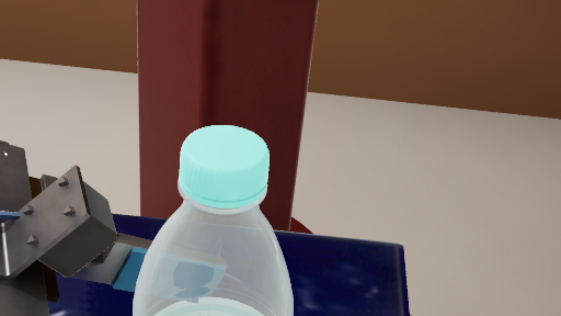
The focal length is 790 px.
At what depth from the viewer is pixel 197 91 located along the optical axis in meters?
0.756

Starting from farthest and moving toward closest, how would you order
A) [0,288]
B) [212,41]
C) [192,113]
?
[192,113] > [212,41] > [0,288]

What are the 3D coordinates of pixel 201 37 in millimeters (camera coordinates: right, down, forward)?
(-72, -109, 722)

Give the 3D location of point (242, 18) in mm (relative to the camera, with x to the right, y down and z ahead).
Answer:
(-34, -127, 722)

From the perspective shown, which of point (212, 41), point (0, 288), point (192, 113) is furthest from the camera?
point (192, 113)

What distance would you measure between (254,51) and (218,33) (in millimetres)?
51

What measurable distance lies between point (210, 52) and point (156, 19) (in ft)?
0.280

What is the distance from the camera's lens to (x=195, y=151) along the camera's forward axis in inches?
10.63

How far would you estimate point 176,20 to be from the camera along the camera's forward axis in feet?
2.443

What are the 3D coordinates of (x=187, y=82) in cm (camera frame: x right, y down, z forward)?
(-8.9, -7.2, 76.6)

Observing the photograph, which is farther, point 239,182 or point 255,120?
point 255,120

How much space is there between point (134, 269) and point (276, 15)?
0.454m

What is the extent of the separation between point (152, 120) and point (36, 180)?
528mm

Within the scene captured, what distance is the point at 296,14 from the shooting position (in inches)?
30.14

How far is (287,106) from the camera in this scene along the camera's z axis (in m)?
0.828

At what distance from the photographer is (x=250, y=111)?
2.602ft

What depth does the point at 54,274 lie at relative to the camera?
11.09 inches

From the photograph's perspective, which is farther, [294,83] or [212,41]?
[294,83]

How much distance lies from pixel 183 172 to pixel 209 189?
1.2 centimetres

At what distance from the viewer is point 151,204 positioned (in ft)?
3.013

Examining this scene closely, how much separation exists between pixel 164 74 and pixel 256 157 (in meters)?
0.542

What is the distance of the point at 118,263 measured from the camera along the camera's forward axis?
0.336 meters

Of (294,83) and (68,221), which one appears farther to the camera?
(294,83)
